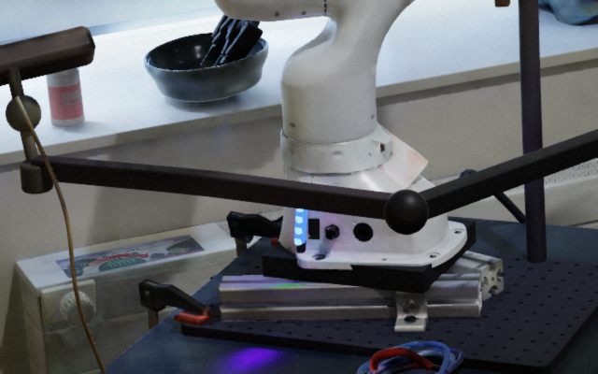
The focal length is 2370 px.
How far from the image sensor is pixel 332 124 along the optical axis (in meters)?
2.725

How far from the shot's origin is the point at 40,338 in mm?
3356

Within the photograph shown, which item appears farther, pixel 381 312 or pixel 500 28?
pixel 500 28

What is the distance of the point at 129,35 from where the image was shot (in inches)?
153.89

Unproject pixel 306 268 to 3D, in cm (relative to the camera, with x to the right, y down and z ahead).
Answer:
(0.9, 9.5, 276.3)

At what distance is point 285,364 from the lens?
8.806 feet

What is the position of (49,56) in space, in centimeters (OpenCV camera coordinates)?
(-23.3, -12.2, 222.0)

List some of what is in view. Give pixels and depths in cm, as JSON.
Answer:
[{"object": "dark blue bowl", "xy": [186, 56], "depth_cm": 360.9}]

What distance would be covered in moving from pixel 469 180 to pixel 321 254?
2.214 ft

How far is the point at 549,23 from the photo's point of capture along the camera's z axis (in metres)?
3.784

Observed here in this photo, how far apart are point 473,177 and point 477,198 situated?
2.0 centimetres

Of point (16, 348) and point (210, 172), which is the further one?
point (16, 348)

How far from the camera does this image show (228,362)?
270.1 centimetres

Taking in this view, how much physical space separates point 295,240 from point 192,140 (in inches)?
28.95

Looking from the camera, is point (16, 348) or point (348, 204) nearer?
point (348, 204)

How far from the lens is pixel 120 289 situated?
3.358 meters

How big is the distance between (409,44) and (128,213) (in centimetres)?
56.5

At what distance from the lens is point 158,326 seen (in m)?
2.815
